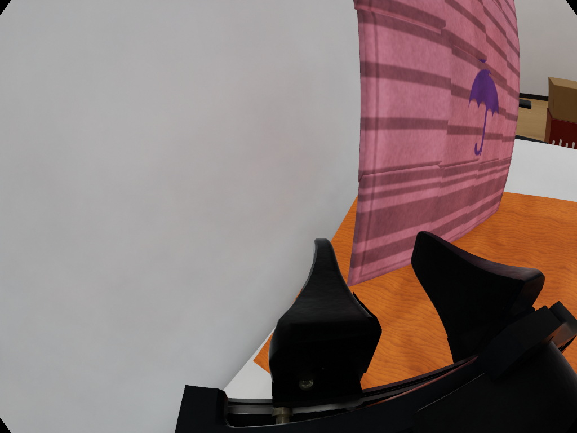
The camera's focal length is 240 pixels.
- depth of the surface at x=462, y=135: 12.9 cm
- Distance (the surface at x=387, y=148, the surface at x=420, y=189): 4.1 cm
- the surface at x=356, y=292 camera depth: 28.9 cm
